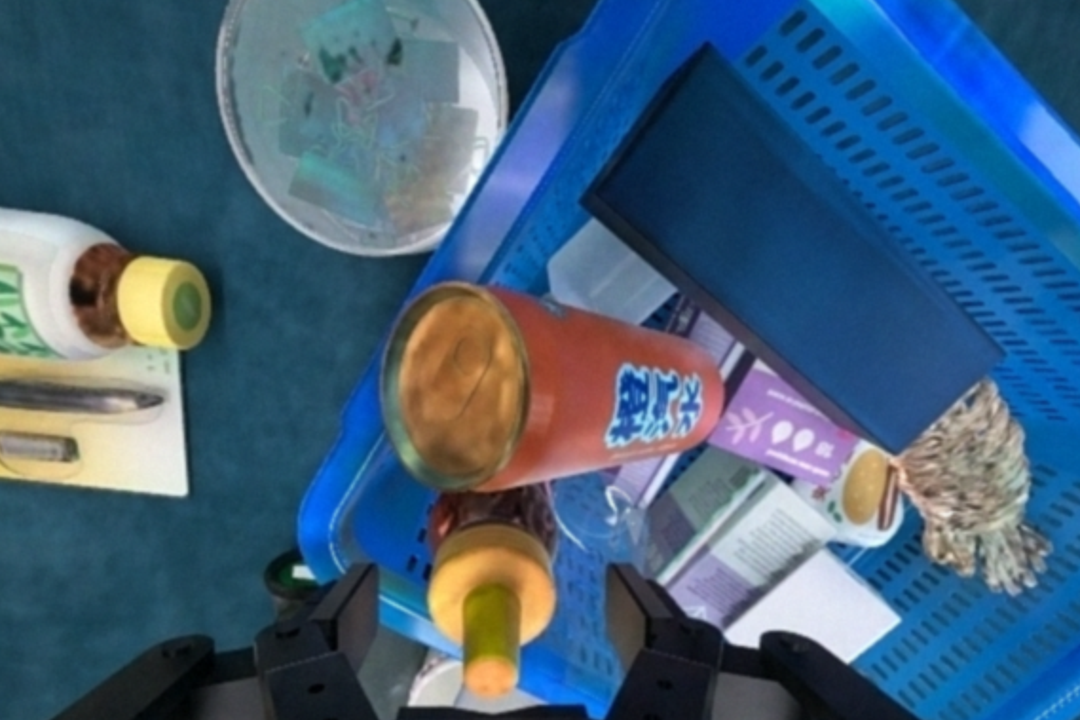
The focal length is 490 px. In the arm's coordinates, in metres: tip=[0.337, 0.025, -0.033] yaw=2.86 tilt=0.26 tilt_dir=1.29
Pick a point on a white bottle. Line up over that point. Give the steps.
White bottle: pixel (16, 272)
Where the gripper would land: (493, 583)
Gap right in the picture ≈ -0.185 m
Gap up in the picture ≈ 0.085 m
Picture right, in the arm's axes = (cos(yaw), sin(yaw)) = (cos(2.86), sin(2.86)) = (-0.961, 0.278)
Picture up, in the arm's axes = (-sin(yaw), cos(yaw)) = (-0.278, -0.961)
Move = gap right × picture right + gap up × picture up = -0.185 × (-0.961, 0.278) + 0.085 × (-0.278, -0.961) = (0.154, -0.133) m
New position = tip + move = (0.337, 0.025) + (0.154, -0.133) = (0.491, -0.108) m
Length of the move = √(0.154² + (-0.133)²) = 0.203 m
Lined up already (within 0.02 m)? 0.203 ≥ 0.02, so no
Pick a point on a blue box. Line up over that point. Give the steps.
Blue box: pixel (915, 346)
Where the gripper would land: (493, 583)
Gap right in the picture ≈ 0.155 m
Gap up in the picture ≈ 0.068 m
Picture right, in the arm's axes = (cos(yaw), sin(yaw)) = (cos(2.86), sin(2.86)) = (-0.961, 0.278)
Picture up, in the arm's axes = (-sin(yaw), cos(yaw)) = (-0.278, -0.961)
Move = gap right × picture right + gap up × picture up = 0.155 × (-0.961, 0.278) + 0.068 × (-0.278, -0.961) = (-0.168, -0.022) m
New position = tip + move = (0.337, 0.025) + (-0.168, -0.022) = (0.169, 0.003) m
Length of the move = √((-0.168)² + (-0.022)²) = 0.169 m
Lined up already (within 0.02 m)? 0.169 ≥ 0.02, so no
